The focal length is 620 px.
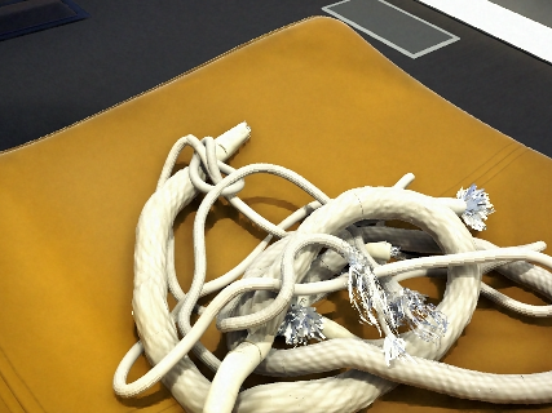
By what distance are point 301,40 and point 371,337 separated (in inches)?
11.20

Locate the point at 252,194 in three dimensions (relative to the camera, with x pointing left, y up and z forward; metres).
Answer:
(0.015, 0.008, 0.413)

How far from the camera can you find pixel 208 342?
13.22 inches

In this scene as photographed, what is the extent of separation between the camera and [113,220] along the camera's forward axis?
384 millimetres

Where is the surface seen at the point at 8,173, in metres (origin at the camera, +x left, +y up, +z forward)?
(0.165, 0.020, 0.383)

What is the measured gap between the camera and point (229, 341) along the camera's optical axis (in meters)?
0.327

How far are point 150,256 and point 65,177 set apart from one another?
0.094m

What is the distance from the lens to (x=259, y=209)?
40.4cm

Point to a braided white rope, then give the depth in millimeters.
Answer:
[325,351], 298 millimeters

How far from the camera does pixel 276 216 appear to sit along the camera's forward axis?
1.319 feet

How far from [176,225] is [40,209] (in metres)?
0.082

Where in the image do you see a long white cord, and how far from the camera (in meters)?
(243, 285), 0.298 meters

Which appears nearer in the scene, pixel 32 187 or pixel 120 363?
pixel 120 363

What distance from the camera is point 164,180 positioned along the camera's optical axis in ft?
1.314

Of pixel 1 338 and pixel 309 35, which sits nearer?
pixel 1 338

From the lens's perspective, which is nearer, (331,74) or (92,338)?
(92,338)

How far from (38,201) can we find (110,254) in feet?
0.187

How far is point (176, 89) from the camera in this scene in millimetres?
465

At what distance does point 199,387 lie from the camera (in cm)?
29.8
